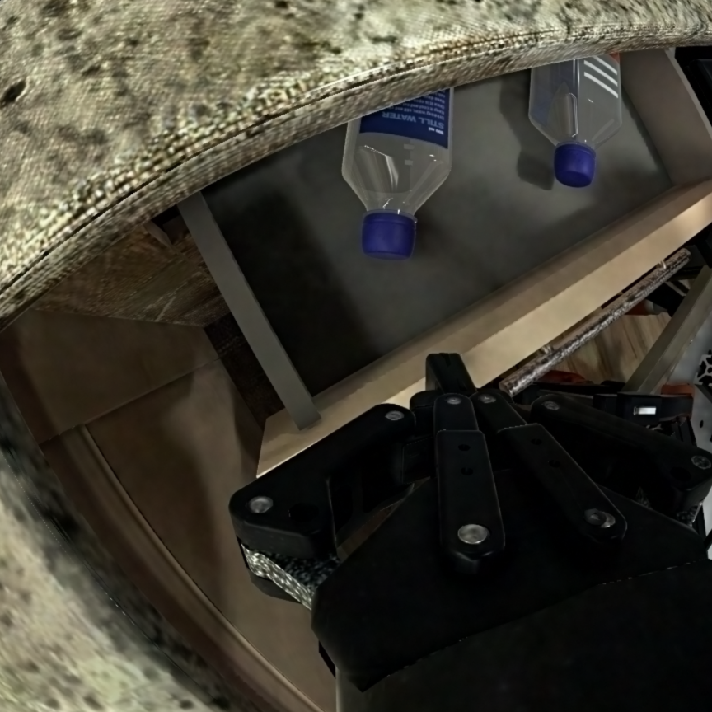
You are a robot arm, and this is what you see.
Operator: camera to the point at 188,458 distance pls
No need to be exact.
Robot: 36 centimetres
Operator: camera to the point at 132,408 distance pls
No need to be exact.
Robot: 30 centimetres
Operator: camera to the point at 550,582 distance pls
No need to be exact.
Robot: 6 centimetres
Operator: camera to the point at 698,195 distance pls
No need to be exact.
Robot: 22 centimetres
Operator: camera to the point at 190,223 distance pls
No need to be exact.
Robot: 18 centimetres
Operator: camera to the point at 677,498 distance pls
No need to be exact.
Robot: 8 centimetres
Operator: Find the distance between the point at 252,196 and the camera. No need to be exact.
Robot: 25 centimetres
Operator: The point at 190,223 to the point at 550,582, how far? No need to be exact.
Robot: 19 centimetres
